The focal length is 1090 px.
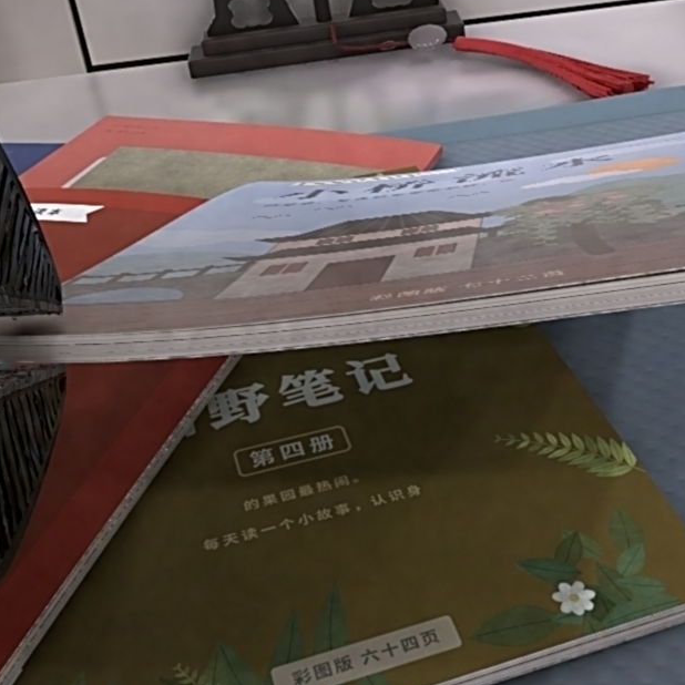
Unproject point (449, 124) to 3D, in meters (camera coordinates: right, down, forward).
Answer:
(0.048, -0.098, 0.486)

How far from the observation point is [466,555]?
0.829 feet

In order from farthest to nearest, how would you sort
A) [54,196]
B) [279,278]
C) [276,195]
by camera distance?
[54,196]
[276,195]
[279,278]

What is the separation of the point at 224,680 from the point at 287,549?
0.036 m

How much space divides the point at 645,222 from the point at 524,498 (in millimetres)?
81

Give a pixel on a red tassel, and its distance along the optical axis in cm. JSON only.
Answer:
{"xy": [620, 81], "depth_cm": 49.7}

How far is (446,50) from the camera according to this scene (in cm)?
59.5

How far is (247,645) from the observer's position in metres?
0.239

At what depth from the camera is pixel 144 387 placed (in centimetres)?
30.0

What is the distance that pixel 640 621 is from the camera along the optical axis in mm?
235

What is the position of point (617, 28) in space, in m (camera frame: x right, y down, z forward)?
(0.153, -0.175, 0.589)

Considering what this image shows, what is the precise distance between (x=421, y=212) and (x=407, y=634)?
10.5 cm

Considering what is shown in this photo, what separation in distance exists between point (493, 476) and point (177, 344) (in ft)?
0.364

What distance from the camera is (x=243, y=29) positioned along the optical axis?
602mm

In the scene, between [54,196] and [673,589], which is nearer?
[673,589]

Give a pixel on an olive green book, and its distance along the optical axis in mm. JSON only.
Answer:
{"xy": [294, 511], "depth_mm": 268}

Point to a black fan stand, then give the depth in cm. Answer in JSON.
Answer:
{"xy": [357, 26], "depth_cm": 59.7}

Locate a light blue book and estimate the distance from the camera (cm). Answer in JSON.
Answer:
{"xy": [490, 225], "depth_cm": 24.4}

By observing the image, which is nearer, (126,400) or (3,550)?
(3,550)

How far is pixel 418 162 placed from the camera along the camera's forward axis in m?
0.441

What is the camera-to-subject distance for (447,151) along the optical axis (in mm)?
462
